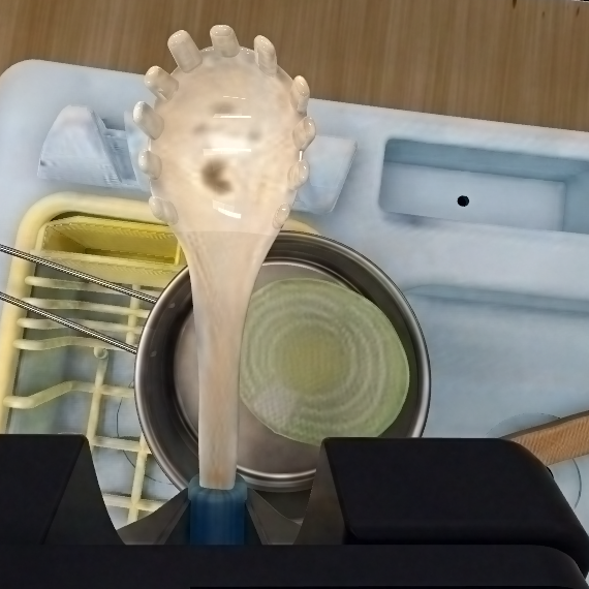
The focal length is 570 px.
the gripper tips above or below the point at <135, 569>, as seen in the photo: Above.
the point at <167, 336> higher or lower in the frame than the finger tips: Higher.
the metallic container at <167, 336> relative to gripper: 21 millimetres to the left; 2 millimetres up; 72 millimetres forward.
